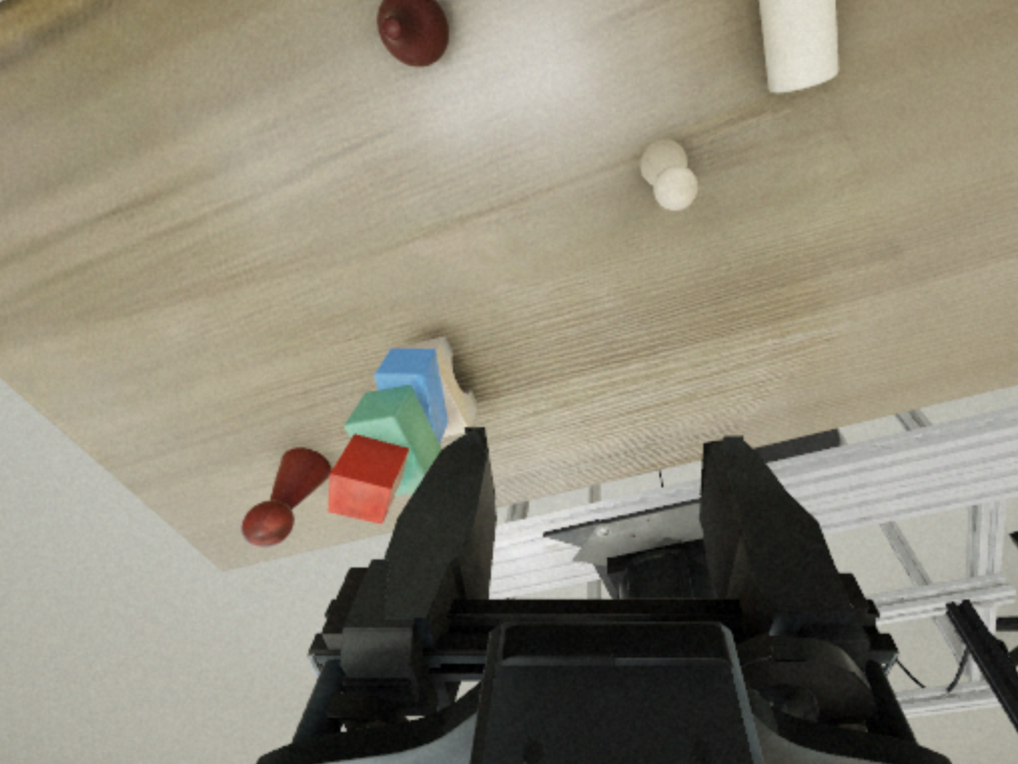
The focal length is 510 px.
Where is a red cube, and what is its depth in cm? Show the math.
Pixel: (363, 494)
Endpoints: (355, 519), (375, 439)
Size in pixels = √((375 − 355)² + (519 − 439)²) = 82 px
True size ≈ 4.1 cm
Distance from the camera = focal length × true size ÷ size in pixels = 510 × 4.1 ÷ 82 = 25.5 cm
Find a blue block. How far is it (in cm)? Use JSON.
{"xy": [427, 373], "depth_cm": 29.6}
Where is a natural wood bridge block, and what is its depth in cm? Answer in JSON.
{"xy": [457, 404], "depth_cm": 33.7}
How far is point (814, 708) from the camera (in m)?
0.08
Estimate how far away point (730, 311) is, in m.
0.33
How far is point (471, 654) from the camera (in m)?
0.09
